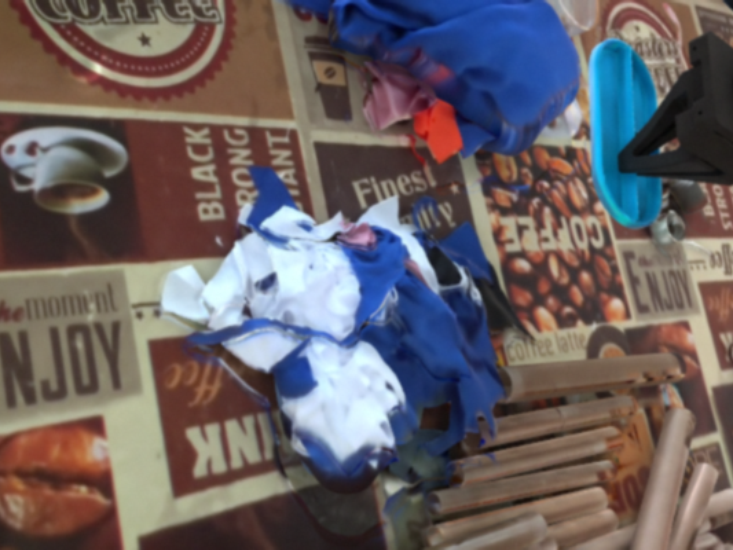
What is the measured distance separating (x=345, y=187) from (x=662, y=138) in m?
0.226

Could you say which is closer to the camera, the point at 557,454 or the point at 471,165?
the point at 557,454

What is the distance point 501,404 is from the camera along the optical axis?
0.730m

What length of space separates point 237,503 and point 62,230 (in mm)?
195

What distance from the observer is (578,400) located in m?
0.791

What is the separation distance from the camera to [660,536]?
2.392 ft

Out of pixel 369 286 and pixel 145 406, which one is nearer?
pixel 145 406

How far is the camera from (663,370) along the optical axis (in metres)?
0.831

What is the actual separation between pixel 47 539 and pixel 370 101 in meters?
0.399

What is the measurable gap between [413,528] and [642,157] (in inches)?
11.76

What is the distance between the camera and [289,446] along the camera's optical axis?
59.6 centimetres

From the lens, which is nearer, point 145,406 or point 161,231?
point 145,406

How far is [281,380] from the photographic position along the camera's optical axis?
579mm

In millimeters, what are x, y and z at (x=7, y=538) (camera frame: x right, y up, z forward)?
(-186, -136, 475)

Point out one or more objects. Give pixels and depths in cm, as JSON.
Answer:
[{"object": "light brown cylinder", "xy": [660, 494], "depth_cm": 76.2}, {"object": "blue tray", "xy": [614, 106], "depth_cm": 65.3}, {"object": "black offcut", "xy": [497, 318], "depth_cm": 73.3}]

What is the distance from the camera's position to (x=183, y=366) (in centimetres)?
56.3

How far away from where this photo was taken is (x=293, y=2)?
69.7cm

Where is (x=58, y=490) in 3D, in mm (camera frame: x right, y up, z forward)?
(-167, -117, 497)
